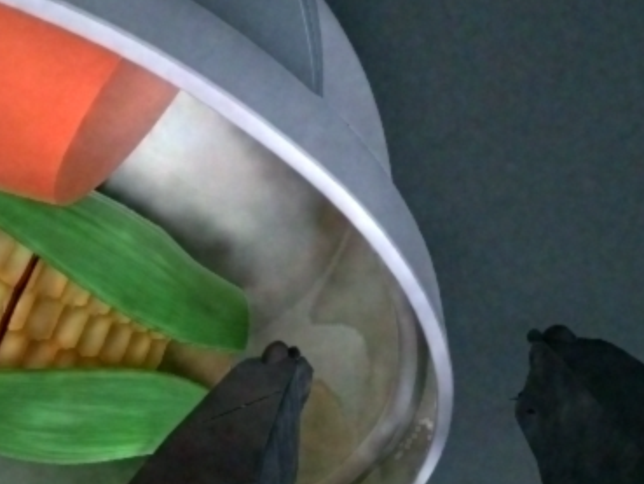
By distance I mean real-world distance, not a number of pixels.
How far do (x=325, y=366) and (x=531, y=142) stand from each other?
54 millimetres

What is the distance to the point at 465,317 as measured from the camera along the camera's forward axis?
15.3 centimetres

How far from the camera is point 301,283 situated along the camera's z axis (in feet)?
0.445

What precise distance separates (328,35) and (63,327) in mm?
56

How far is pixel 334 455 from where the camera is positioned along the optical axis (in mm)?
104

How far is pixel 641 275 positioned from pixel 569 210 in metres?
0.027

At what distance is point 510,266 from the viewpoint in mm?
141

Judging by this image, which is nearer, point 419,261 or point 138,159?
point 419,261

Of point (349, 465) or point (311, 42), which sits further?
point (349, 465)

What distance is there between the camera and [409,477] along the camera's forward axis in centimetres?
8.6

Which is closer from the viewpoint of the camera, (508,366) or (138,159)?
(138,159)

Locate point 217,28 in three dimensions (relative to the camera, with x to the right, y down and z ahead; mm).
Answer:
(-8, -16, 50)

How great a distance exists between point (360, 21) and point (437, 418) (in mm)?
61

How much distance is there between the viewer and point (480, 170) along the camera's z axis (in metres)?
0.123

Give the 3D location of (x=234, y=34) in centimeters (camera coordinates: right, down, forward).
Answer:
(-0.7, -1.6, 5.1)

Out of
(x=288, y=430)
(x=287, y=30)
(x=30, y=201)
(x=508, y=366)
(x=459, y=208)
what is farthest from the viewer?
(x=508, y=366)

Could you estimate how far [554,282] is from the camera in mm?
145

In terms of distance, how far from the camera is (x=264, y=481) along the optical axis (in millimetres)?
64

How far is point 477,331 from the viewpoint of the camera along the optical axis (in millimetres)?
157

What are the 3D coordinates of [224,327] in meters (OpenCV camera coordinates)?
(-0.016, 0.014, 0.110)

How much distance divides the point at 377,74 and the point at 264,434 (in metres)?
0.065

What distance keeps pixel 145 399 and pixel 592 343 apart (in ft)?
0.208

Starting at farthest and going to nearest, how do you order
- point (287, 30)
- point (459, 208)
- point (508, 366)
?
point (508, 366), point (459, 208), point (287, 30)
